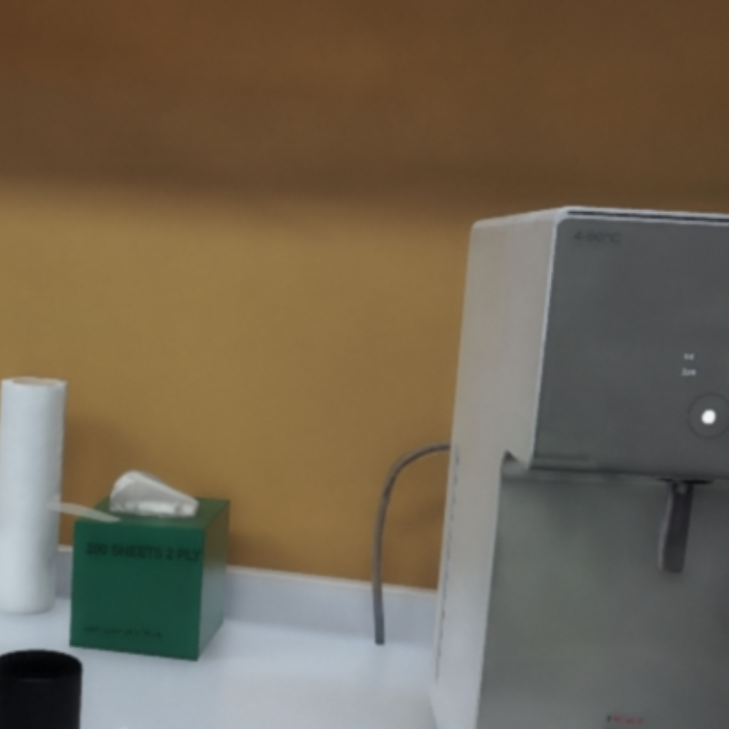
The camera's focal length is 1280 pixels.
In camera coordinates, the surface at (102, 38) has a depth of 118.8 centimetres.
The white paper roll at (25, 591) is at a depth of 115.5 centimetres.
Looking through the camera, the green tissue box at (162, 543) is about 106.4 centimetres away.
Between the surface at (610, 205) and the surface at (443, 724), the lens is nearest to the surface at (443, 724).
The depth of the surface at (635, 331) is 64.4 centimetres.
The distance from the camera to the surface at (640, 528) is 74.7 centimetres.
